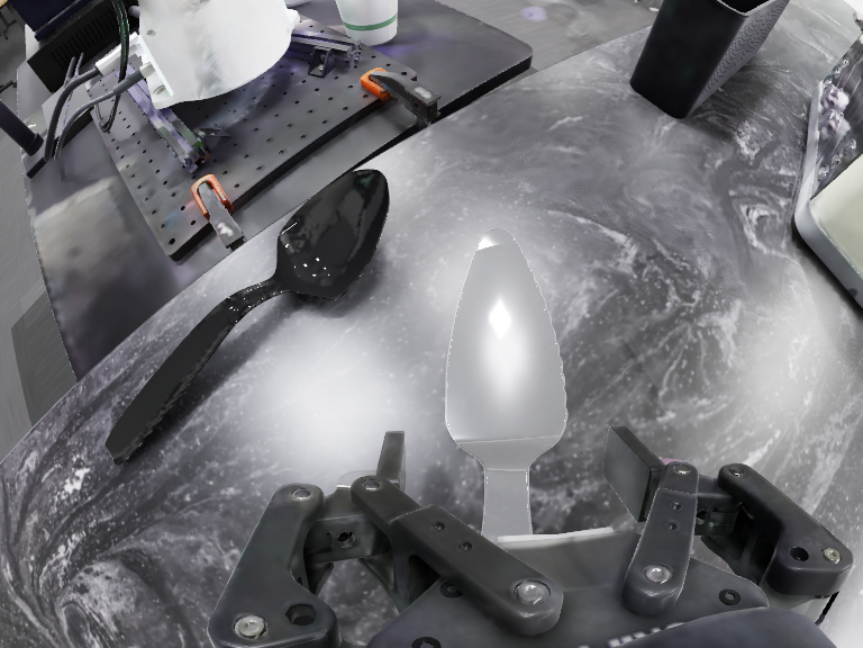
How far in the gripper's pointing direction does the black spoon at (339, 214) lie beyond the fingertips (centimeters)? No need to be exact. Digits only.
Answer:
8
How far in the gripper's pointing direction does the cake server at (518, 426) lie beyond the fingertips (centimeters)? No need to be exact. Digits only.
Answer:
3
How far in the gripper's pointing direction does pixel (418, 396) lie beyond the fingertips (centimeters)? No need to be exact. Digits only.
Answer:
5
How far in the gripper's pointing direction does pixel (450, 460) lie beyond the fingertips (centimeters)? No need to be exact. Digits only.
Answer:
3
